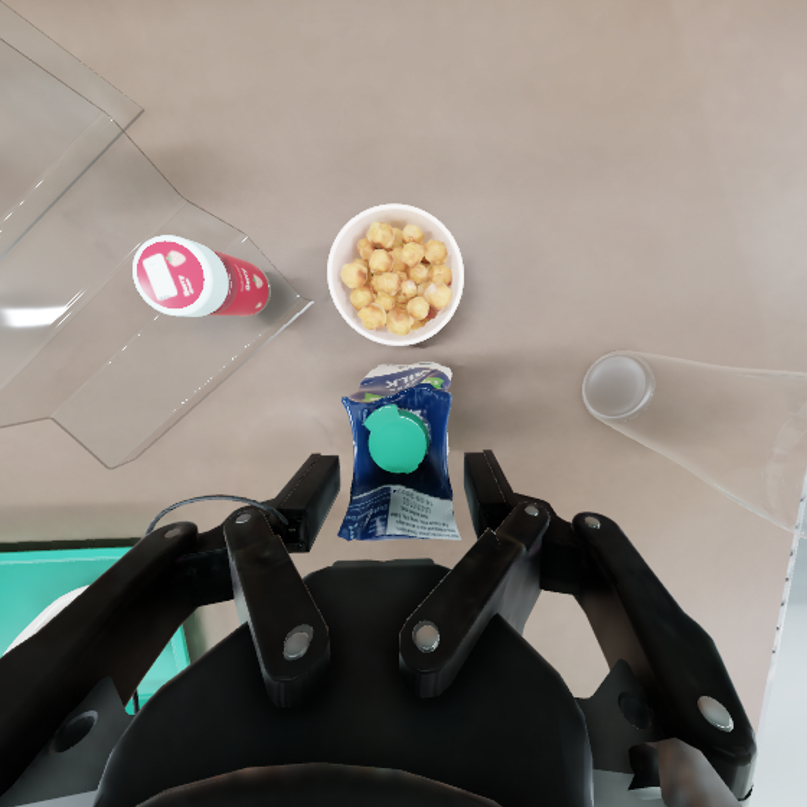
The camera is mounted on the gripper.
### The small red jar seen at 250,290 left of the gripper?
yes

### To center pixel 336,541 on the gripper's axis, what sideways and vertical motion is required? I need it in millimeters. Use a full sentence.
It's 100 millimetres left and 192 millimetres down in the gripper's frame.

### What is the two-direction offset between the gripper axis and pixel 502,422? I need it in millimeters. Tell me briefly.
Move the gripper 103 millimetres right and 38 millimetres down.

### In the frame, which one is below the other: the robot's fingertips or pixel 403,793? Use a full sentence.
In the frame, pixel 403,793 is below the robot's fingertips.

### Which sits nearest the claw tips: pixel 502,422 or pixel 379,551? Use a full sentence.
Of pixel 502,422 and pixel 379,551, the one the claw is nearest to is pixel 502,422.

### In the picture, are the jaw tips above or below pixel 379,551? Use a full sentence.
In the picture, the jaw tips are above pixel 379,551.

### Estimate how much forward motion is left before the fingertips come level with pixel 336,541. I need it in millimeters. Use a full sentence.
The forward distance from the fingertips along the gripper's pointing direction to pixel 336,541 is 167 millimetres.

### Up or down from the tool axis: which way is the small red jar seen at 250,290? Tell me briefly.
Move up.

